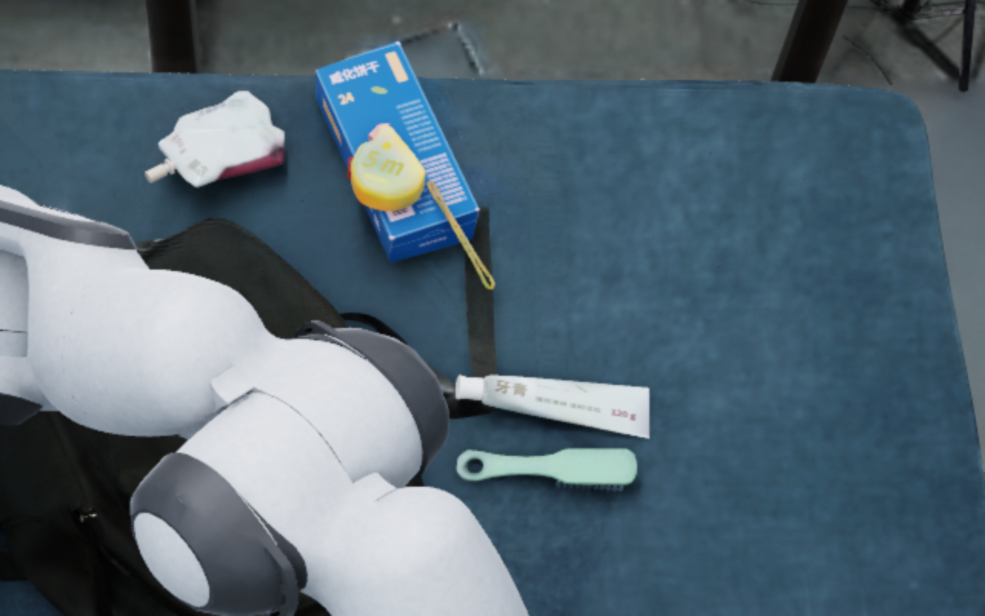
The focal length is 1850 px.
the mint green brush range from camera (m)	1.71
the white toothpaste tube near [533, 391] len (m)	0.16
